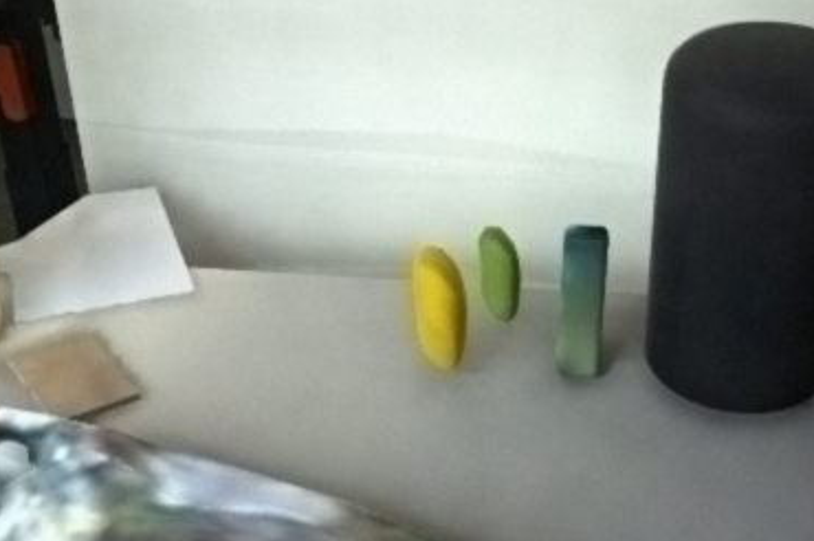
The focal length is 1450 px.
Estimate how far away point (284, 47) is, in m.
0.841
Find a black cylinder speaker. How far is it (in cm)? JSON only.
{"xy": [729, 218], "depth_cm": 66.1}
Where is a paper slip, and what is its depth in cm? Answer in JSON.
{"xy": [117, 243], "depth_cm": 84.2}
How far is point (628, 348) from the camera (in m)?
0.780
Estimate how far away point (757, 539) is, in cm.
66.7
